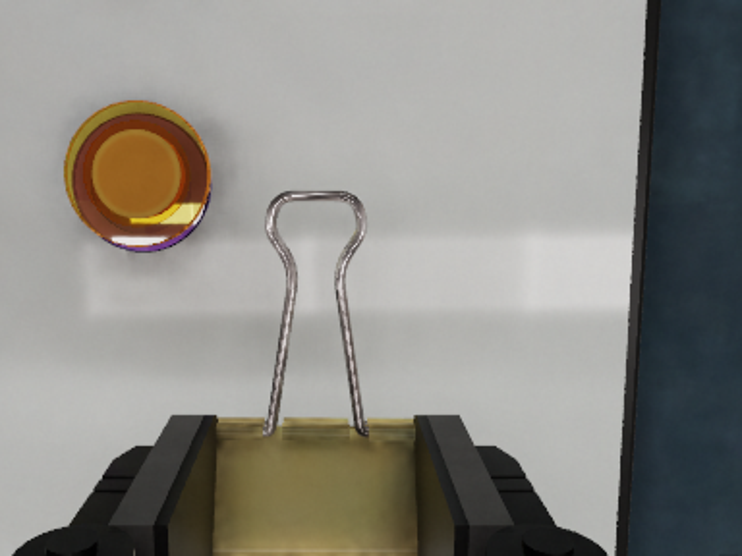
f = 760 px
Before I do anything, I need to know how wide the orange disc seen at (161, 178) is. I need it in millimeters.
Answer:
I'd estimate 30 mm.
The yellow binder clip seen at (292, 487) — depth (millimeters)?
Answer:
Roughly 117 mm.
